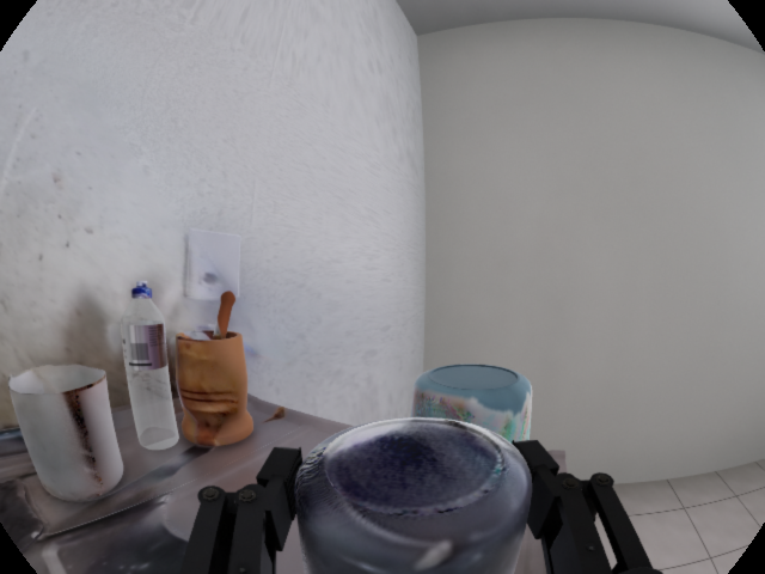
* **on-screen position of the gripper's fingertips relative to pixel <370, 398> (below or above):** below
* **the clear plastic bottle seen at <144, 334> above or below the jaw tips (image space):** above
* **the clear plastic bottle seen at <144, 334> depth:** 0.300 metres
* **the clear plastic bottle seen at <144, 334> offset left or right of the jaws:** 0.302 metres left
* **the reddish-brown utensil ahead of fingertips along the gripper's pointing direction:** 0.351 metres
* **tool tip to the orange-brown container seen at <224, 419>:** 0.373 metres
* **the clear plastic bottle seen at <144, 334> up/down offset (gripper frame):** 0.022 metres down
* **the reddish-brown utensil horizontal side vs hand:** left
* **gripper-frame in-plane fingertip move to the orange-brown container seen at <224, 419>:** 0.225 metres left, 0.151 metres down
